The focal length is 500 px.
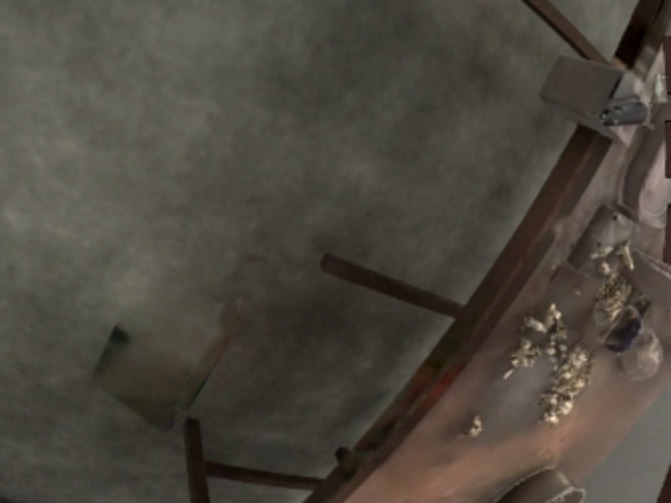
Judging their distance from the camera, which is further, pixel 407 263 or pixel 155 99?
pixel 407 263

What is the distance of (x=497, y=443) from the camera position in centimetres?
88.8

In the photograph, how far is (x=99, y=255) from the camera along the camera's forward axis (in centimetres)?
130.7

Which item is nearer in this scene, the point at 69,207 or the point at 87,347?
the point at 69,207

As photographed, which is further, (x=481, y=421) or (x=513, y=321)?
(x=481, y=421)

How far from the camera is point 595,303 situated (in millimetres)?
772

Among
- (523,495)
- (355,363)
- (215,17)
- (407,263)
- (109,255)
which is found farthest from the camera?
(355,363)

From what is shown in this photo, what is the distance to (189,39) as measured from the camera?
43.36 inches

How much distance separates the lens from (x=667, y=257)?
185 mm

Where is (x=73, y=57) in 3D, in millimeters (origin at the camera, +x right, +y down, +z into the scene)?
(-644, -462, 1029)

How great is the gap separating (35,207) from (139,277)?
0.367 metres

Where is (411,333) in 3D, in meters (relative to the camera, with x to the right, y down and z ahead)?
(0.282, 0.307, 1.818)

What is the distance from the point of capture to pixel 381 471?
2.646 ft

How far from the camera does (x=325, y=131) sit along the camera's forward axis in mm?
1333

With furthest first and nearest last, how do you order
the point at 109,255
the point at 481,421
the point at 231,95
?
the point at 109,255
the point at 231,95
the point at 481,421

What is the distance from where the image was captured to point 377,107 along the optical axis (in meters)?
1.344

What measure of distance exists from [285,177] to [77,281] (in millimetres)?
691

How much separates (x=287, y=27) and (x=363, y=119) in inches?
13.31

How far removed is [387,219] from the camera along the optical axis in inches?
60.50

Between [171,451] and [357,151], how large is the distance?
1.346 meters

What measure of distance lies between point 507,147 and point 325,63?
693 mm

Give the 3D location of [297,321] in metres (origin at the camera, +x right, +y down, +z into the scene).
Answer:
(-0.123, 0.232, 1.627)

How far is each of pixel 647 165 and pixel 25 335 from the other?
166.0cm
